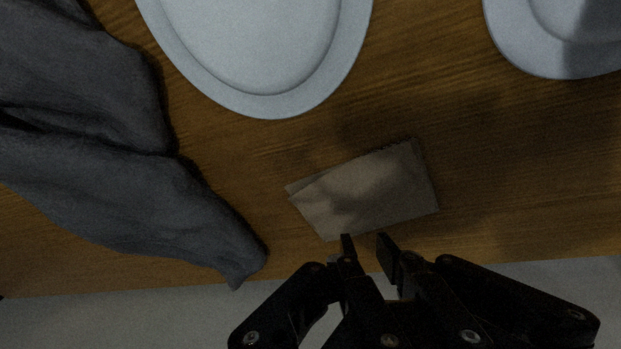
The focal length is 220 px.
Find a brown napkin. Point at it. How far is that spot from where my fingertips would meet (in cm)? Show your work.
Where the fingertips would meet: at (363, 244), depth ≈ 16.9 cm
Brown napkin: at (371, 192), depth ≈ 26.2 cm
Ahead = object depth - fingertip depth = 26.2 - 16.9 = 9.3 cm
Right of the fingertips ≈ 2.7 cm
Down from the fingertips ≈ -4.5 cm
Total distance = √(ahead² + right² + down²) = √(9.3² + 2.7² + (-4.5)²) = 10.7 cm
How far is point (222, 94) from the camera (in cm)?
21.1
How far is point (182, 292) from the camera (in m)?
0.50
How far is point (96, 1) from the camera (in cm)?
17.8
